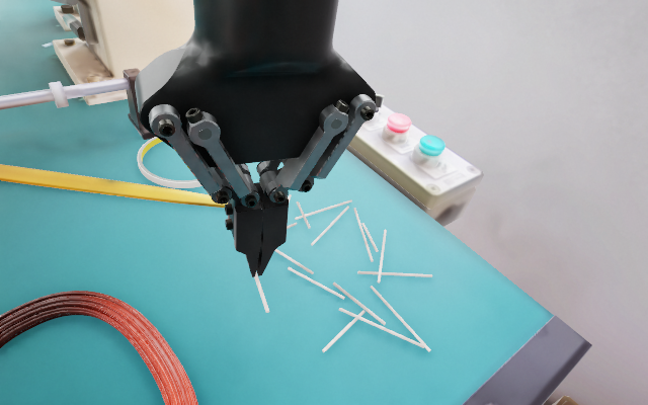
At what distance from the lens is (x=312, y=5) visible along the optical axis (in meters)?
0.122

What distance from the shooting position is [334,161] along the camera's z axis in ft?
0.576

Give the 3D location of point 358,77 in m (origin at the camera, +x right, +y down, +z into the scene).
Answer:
(0.014, -0.050, 0.160)

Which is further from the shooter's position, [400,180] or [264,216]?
[400,180]

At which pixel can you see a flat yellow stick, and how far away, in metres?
(136, 188), 0.323 metres

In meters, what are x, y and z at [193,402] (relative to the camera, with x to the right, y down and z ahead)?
(-0.067, 0.102, 0.204)

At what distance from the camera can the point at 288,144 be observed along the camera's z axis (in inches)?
6.59

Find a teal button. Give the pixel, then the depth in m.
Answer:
[429,145], 0.369 m

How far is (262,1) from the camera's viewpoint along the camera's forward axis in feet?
0.380

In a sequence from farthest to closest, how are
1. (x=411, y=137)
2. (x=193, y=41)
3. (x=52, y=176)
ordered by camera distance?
(x=411, y=137)
(x=52, y=176)
(x=193, y=41)

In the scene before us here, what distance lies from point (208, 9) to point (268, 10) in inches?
0.80

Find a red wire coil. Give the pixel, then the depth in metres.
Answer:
[176,378], 0.212 metres

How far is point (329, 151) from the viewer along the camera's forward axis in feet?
0.569

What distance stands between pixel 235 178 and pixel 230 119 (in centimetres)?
2.4

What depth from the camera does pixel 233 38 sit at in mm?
124

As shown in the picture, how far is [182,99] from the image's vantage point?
13.8 centimetres

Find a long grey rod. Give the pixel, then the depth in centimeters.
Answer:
[25,98], 31.6 centimeters

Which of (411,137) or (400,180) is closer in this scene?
(400,180)

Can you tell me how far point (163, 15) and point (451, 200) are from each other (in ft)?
1.148

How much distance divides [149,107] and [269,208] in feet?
0.241

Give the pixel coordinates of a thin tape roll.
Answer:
(155,140)

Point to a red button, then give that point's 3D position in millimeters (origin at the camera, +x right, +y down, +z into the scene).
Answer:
[401,124], at (76, -77, 392)

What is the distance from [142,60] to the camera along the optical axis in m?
0.434
